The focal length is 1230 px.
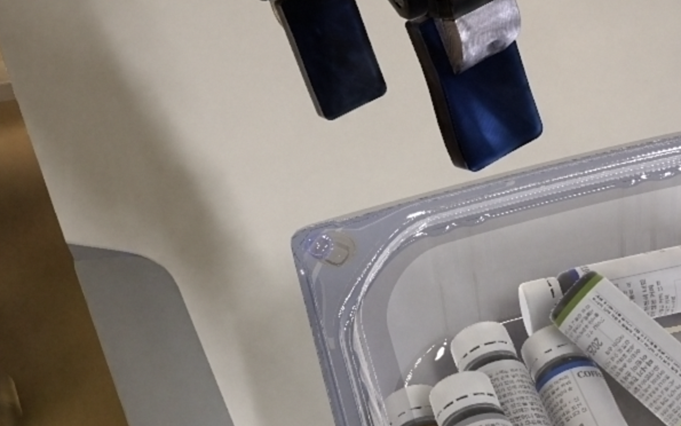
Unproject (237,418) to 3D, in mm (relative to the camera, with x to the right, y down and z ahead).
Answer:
(-37, 74, 444)

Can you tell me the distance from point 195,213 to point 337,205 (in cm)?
5.8

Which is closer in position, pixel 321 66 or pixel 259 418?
pixel 321 66

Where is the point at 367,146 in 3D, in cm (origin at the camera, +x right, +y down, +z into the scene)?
(1.2, -2.8, 52.1)

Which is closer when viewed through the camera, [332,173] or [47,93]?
[332,173]

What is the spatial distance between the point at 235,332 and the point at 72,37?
0.631 ft

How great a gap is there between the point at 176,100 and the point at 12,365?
0.88 m

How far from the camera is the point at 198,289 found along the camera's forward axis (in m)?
0.48

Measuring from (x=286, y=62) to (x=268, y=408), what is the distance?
0.585 ft

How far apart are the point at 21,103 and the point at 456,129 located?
1.082 feet

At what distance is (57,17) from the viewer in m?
0.60

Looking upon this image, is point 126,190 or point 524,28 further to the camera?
point 524,28

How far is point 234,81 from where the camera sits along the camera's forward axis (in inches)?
21.83

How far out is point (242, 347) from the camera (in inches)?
18.25

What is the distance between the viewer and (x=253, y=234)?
1.633ft

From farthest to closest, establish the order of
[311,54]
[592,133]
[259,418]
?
[592,133] > [259,418] > [311,54]

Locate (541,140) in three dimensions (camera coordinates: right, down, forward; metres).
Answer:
(0.084, -0.030, 0.512)

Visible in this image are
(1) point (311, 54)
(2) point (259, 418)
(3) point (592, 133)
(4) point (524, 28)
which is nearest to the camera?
(1) point (311, 54)

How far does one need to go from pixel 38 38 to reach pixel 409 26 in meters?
0.35

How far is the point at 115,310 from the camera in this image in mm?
494

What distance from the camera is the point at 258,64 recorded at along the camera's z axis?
1.836 feet

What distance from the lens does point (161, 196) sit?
0.52 metres

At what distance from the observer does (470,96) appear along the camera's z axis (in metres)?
0.28
